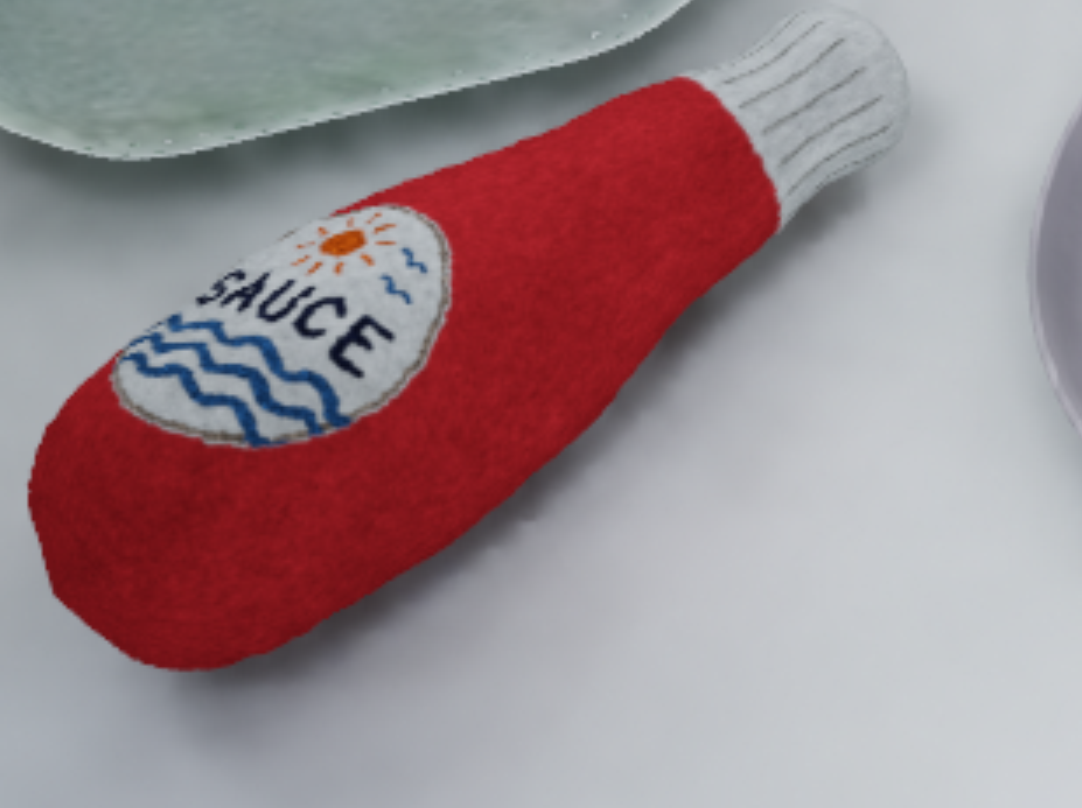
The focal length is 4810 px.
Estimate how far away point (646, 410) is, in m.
1.105
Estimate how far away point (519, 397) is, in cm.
105.7
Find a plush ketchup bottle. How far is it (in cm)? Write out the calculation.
Pixel: (215, 466)
Opposite edges: (56, 594), (889, 40)
Size in the image = √((889 − 56)² + (594 − 40)²) = 1000 px
Actual size ≈ 22.9 cm
Distance from the camera = focal length × actual size / size in the image = 4810 × 22.9 / 1000 = 110.1 cm
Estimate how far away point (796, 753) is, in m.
1.016
